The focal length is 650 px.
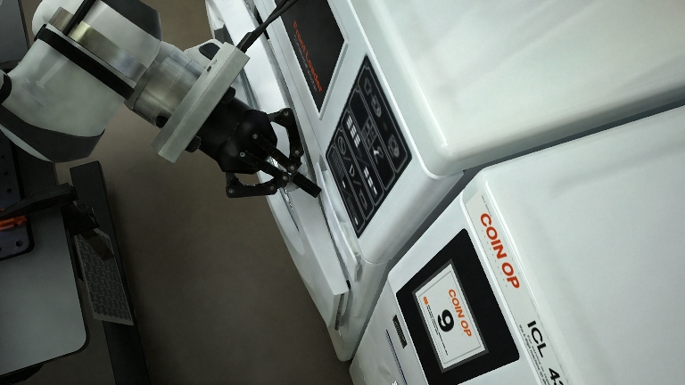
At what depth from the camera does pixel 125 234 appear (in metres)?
1.63

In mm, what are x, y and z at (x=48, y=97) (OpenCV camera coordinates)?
(-262, -85, 580)

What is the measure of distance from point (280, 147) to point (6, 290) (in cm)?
38.9

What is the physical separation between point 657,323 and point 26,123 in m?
0.52

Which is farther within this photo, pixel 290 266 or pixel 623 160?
pixel 290 266

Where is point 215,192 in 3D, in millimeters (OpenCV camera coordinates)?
(-330, 1, 1686)

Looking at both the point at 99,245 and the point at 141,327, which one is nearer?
the point at 99,245

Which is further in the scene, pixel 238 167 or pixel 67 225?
pixel 67 225

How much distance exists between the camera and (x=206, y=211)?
1.67 metres

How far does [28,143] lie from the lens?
586mm

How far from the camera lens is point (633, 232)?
47.6 centimetres

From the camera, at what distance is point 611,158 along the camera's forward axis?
1.625ft

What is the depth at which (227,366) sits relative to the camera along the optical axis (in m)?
1.53

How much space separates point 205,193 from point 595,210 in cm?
131.9

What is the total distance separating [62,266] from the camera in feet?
2.73

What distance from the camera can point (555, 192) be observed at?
19.09 inches

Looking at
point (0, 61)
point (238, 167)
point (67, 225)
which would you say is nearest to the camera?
point (238, 167)

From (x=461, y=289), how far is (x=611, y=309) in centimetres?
12.7

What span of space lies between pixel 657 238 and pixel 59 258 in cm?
69.6

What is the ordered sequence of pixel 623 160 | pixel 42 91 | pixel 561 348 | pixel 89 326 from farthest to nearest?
pixel 89 326 > pixel 42 91 > pixel 623 160 > pixel 561 348

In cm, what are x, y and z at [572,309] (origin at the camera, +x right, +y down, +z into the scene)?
(15.9, 8.1, 45.0)

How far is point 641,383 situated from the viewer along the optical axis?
436 mm

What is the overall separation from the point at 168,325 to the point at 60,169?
1.675 feet
